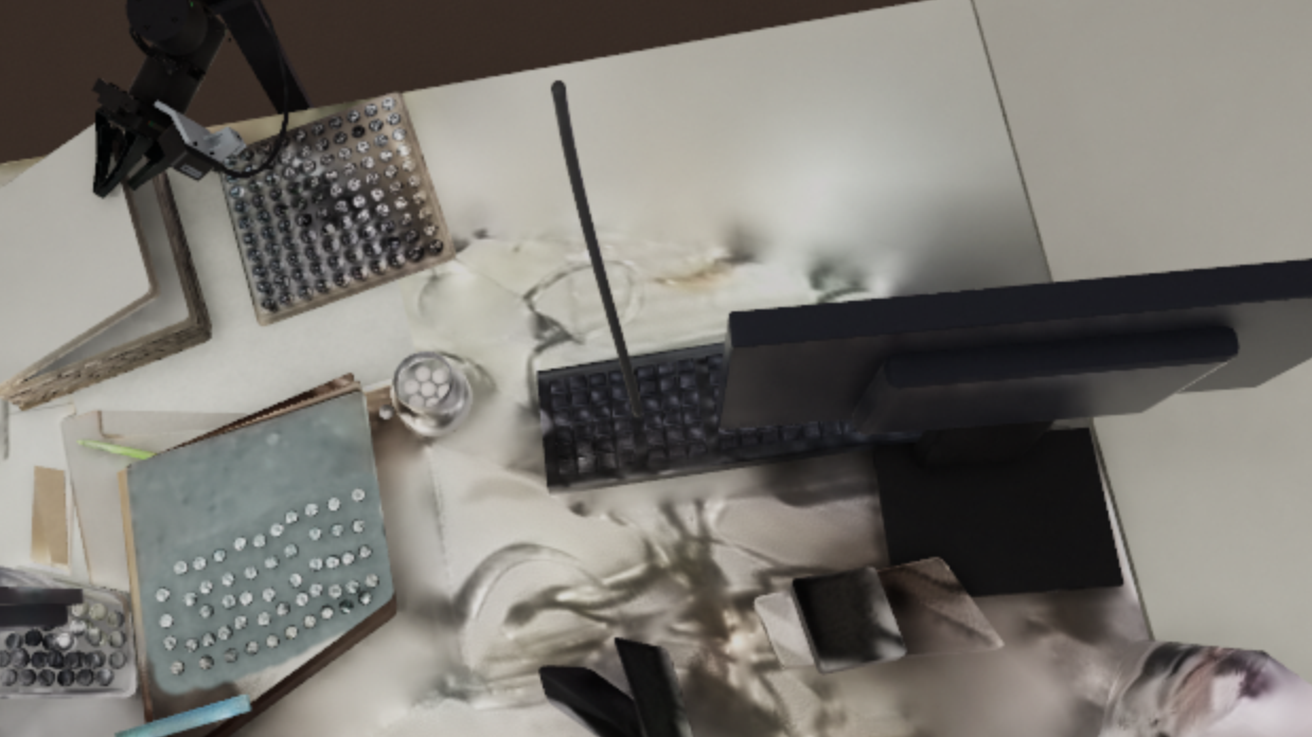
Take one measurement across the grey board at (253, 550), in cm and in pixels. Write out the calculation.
Actual span ~ 27.3 cm
Edges: (234, 421), (276, 702)
Span in the image = sqrt((276 - 234)**2 + (702 - 421)**2) = 284 px
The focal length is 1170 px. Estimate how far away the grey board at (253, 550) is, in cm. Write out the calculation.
Distance = focal length * actual span / span in the image = 1170 * 27.3 / 284 = 112.5 cm
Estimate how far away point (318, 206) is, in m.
1.25
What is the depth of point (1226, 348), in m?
0.78
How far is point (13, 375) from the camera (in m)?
1.17
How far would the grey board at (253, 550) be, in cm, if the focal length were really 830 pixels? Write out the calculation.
Distance = focal length * actual span / span in the image = 830 * 27.3 / 284 = 79.8 cm
